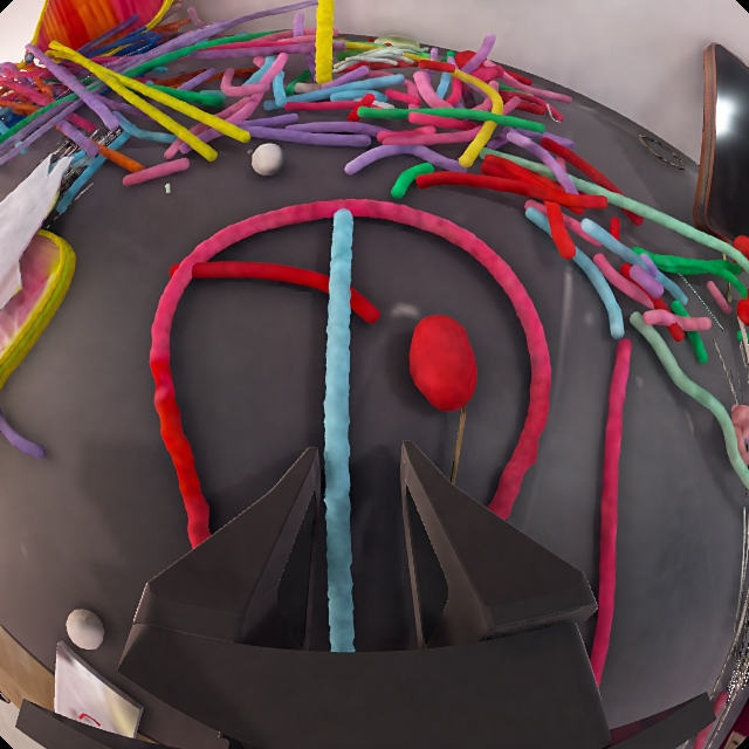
What is the lateral distance, with direction, from the gripper tips to the short pink rod @ 156,170?
=> Left by 115 mm
What is the lateral distance, with direction, from the gripper tips to the purple rod @ 308,126?
=> Left by 27 mm
What is the lateral distance, with direction, from the gripper tips to the long light green pipe cleaner @ 721,247?
=> Right by 210 mm
What is the lateral distance, with direction, from the gripper tips to the point at 284,362?
=> Left by 28 mm
What is the lateral distance, with direction, from the gripper tips to the point at 191,152?
=> Left by 99 mm
